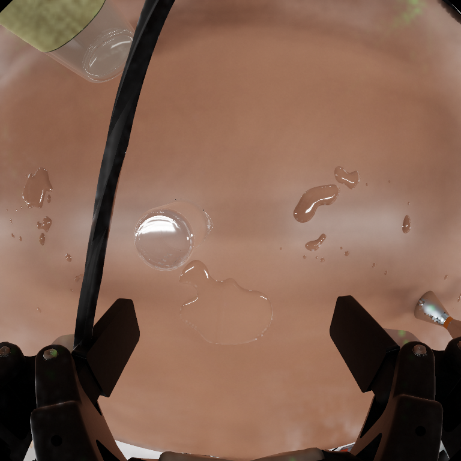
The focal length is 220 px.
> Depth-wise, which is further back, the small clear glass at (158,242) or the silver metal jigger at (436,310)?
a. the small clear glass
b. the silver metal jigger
b
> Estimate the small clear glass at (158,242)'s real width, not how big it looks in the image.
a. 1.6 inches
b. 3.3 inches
a
